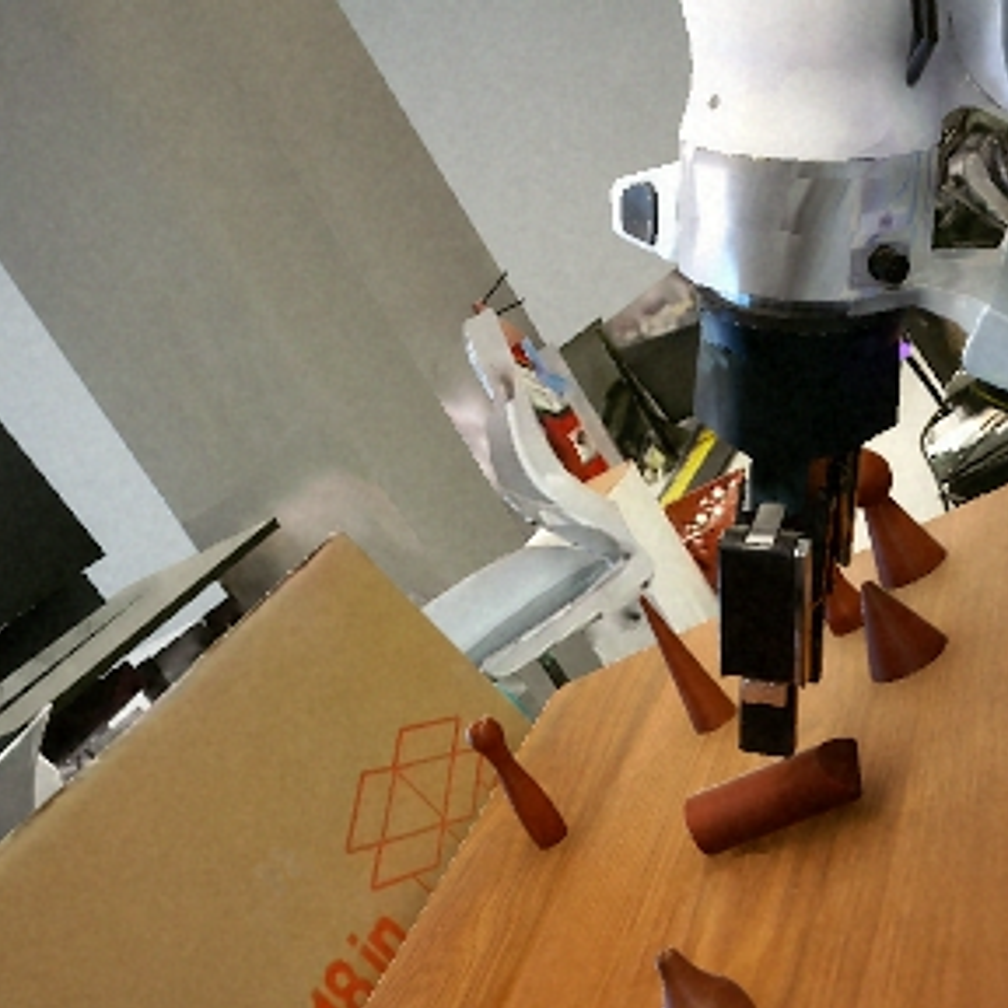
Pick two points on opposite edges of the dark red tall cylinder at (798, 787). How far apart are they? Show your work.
True span: about 7.6 cm
Edge pixels: (689, 830), (860, 764)
Span in pixels = sqrt((860 - 689)^2 + (830 - 764)^2) = 183 px
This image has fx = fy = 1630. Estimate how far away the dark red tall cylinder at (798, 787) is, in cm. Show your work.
Distance = focal length * true span / span in pixels = 1630 * 7.6 / 183 = 67.7 cm
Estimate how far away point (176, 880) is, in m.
0.74
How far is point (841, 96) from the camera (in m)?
0.51
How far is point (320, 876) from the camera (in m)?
0.80
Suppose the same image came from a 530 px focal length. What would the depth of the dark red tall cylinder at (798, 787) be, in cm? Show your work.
Distance = focal length * true span / span in pixels = 530 * 7.6 / 183 = 22.0 cm
